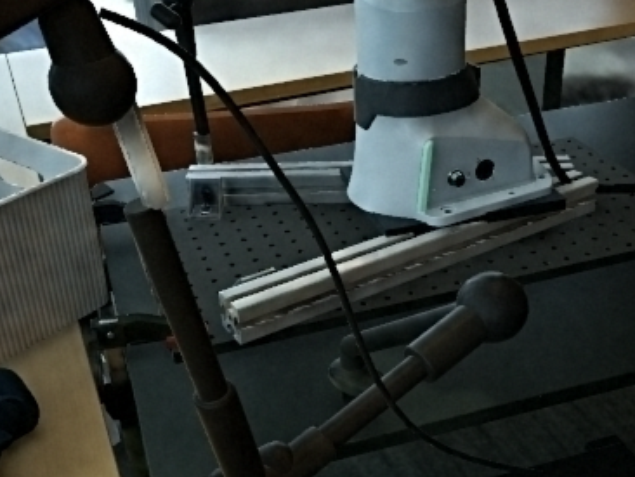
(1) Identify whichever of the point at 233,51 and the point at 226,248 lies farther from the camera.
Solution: That's the point at 233,51.
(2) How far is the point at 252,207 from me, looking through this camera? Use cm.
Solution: Depth: 104 centimetres.
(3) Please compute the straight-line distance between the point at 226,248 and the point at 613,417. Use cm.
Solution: roughly 120 centimetres
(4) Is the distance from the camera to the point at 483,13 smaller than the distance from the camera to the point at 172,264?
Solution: no
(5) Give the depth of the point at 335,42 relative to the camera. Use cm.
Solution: It's about 175 centimetres away.
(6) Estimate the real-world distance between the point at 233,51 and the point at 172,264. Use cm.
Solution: Estimated: 145 centimetres.
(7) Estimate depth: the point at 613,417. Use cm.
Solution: 181 centimetres or so.
